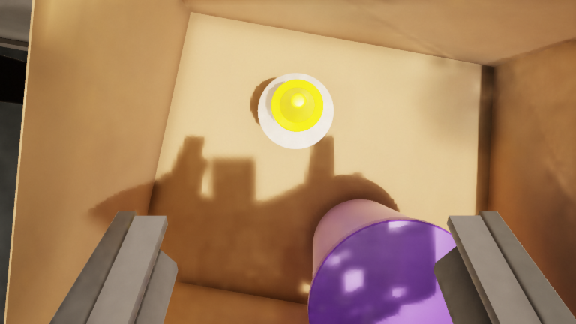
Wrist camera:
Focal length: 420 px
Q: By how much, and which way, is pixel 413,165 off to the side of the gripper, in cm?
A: Right 8.1 cm
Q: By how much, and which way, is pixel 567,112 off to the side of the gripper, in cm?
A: Right 13.3 cm
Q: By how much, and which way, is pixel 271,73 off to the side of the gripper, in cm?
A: Left 1.6 cm
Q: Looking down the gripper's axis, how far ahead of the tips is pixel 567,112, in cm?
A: 9.8 cm
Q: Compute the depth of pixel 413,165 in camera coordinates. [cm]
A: 28.3 cm
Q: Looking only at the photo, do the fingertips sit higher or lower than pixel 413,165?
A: Lower
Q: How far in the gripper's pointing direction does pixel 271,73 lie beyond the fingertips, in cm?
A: 17.9 cm
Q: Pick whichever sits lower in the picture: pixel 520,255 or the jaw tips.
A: Pixel 520,255
